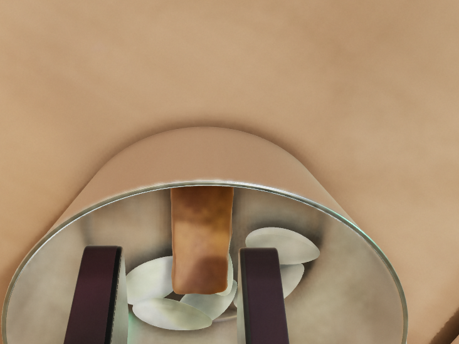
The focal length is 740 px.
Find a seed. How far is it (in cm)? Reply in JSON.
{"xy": [165, 310], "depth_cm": 15.9}
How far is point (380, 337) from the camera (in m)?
0.138
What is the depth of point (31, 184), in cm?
15.2
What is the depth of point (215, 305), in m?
0.162
